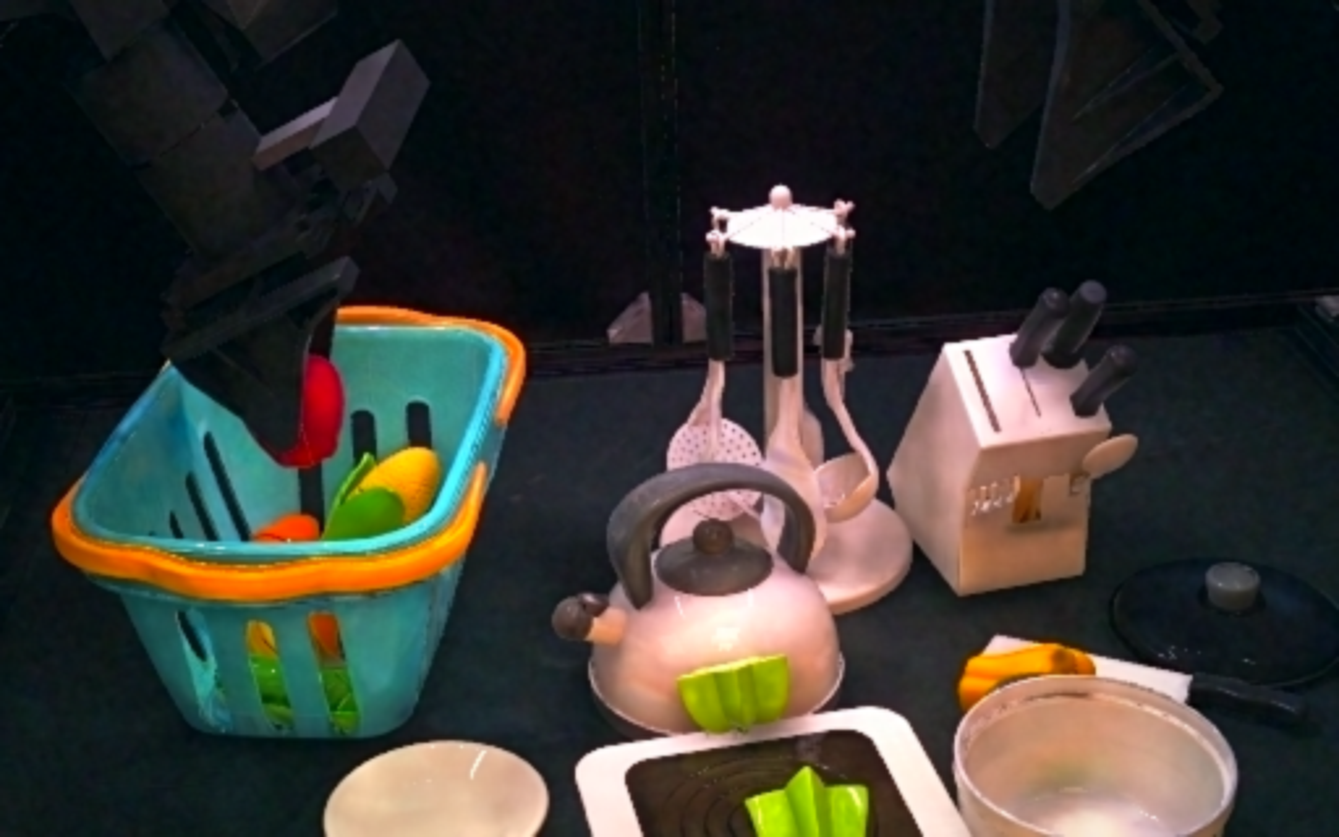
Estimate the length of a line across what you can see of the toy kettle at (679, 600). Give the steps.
Actual size ≈ 12.9 cm
Edges: (551, 620), (813, 580)
Size in pixels = √((813 − 551)² + (620 − 580)²) = 265 px
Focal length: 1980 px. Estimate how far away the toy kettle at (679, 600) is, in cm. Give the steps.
Distance = focal length × actual size / size in pixels = 1980 × 12.9 / 265 = 96.4 cm
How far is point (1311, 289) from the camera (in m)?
1.358
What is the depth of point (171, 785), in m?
0.923
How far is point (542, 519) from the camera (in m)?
1.137
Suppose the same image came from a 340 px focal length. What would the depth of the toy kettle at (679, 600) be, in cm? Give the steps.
Distance = focal length × actual size / size in pixels = 340 × 12.9 / 265 = 16.6 cm
